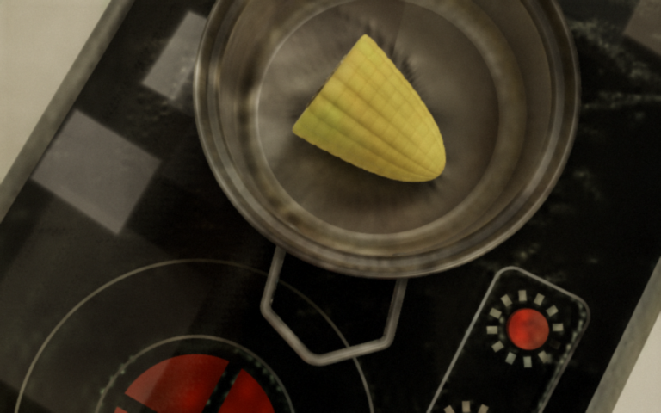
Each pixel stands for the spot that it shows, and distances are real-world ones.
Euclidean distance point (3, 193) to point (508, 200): 150 millimeters
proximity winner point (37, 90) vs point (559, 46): point (559, 46)
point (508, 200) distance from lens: 142 millimeters
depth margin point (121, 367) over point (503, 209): 23 millimeters
